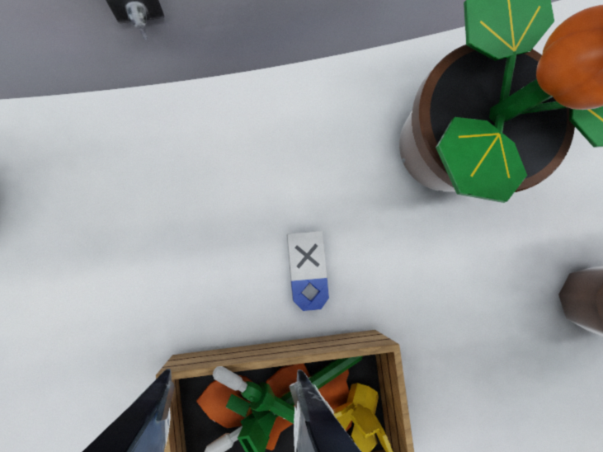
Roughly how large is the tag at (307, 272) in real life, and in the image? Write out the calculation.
Physical span ≈ 5.2 cm
Edge pixels: (304, 232), (311, 310)
Span in the image = √((311 − 304)² + (310 − 232)²) = 78 px
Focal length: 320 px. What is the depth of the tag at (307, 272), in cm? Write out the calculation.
Distance = focal length × physical span ÷ span in the image = 320 × 5.2 ÷ 78 = 21.3 cm
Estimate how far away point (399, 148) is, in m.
0.220
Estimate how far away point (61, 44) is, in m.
0.627
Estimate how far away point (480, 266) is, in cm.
21.9
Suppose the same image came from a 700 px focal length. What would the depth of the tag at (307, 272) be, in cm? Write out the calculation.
Distance = focal length × physical span ÷ span in the image = 700 × 5.2 ÷ 78 = 46.7 cm
